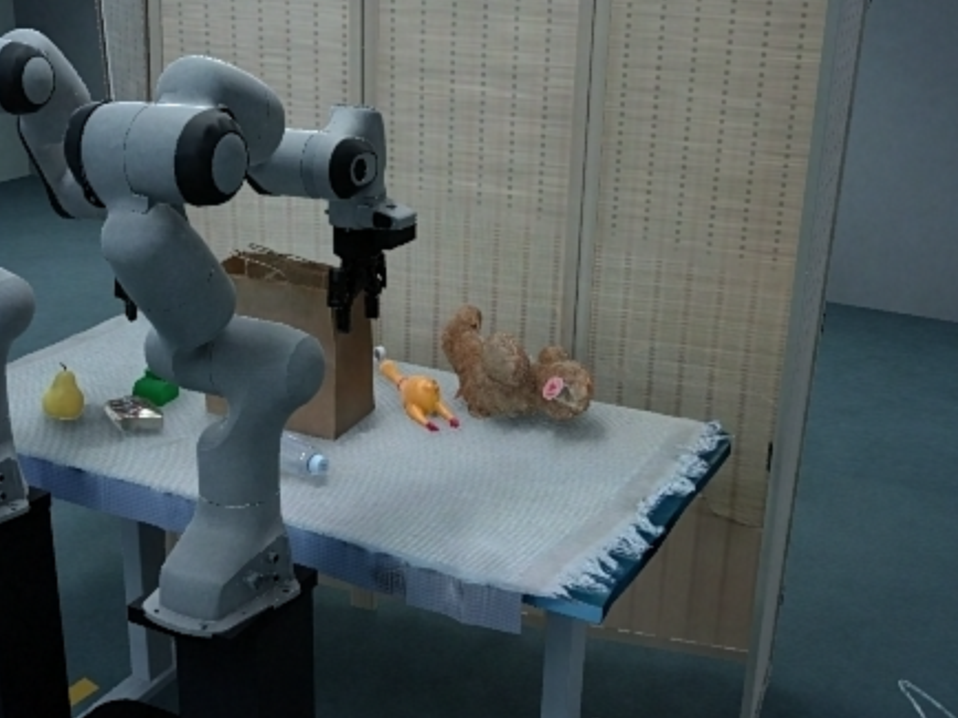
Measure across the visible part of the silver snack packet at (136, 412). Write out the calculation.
Real size ~ 9.3 cm
Edges: (108, 416), (161, 409)
Size in pixels = sqrt((161 - 108)**2 + (416 - 409)**2) = 53 px
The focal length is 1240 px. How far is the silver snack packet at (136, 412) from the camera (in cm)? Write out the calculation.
Distance = focal length * real size / size in pixels = 1240 * 9.3 / 53 = 217.6 cm
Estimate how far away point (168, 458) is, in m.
2.152
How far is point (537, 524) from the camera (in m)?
1.975
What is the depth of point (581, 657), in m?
2.258
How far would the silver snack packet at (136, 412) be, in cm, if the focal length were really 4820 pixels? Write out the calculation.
Distance = focal length * real size / size in pixels = 4820 * 9.3 / 53 = 845.8 cm
